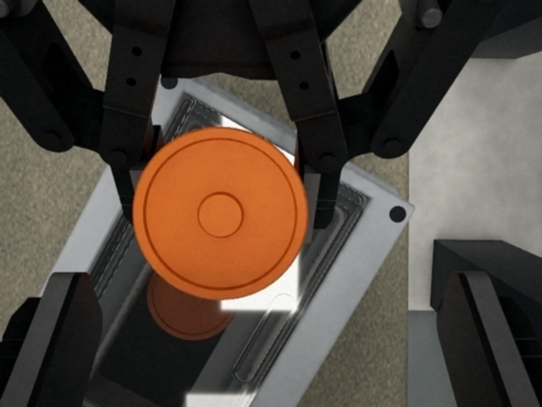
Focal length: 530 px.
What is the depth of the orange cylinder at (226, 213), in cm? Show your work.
Real size: about 4.8 cm
Opposite edges: (133, 213), (308, 213)
Size in pixels = 308 - 133 = 175 px
Distance = focal length * real size / size in pixels = 530 * 4.8 / 175 = 14.5 cm
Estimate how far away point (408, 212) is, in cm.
26.0
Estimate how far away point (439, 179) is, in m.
1.068
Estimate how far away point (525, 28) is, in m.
0.749
